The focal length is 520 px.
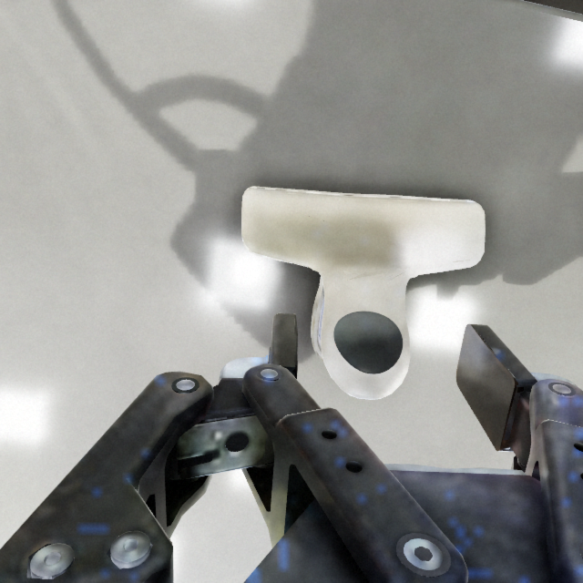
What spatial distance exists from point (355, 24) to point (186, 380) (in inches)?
5.37

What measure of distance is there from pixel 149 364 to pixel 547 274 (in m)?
0.17

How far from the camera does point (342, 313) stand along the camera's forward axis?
6.84 inches

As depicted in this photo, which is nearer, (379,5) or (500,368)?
(500,368)

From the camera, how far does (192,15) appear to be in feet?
0.58

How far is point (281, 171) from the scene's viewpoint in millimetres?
192

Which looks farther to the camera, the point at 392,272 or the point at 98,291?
the point at 98,291

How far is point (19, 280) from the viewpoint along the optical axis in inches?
8.02

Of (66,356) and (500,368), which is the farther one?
(66,356)

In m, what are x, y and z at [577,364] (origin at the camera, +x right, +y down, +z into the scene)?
(0.121, 0.031, 0.219)

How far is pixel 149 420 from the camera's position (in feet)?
0.32

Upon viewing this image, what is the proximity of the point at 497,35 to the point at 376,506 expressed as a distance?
170 millimetres

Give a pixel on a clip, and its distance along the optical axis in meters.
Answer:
(367, 275), 0.181 meters

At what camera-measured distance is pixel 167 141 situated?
0.19 m

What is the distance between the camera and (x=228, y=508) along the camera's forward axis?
23.9cm

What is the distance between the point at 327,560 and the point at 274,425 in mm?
30

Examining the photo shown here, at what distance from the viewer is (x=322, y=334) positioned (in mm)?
175

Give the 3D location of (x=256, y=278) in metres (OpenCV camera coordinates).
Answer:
(-0.014, -0.005, 0.205)
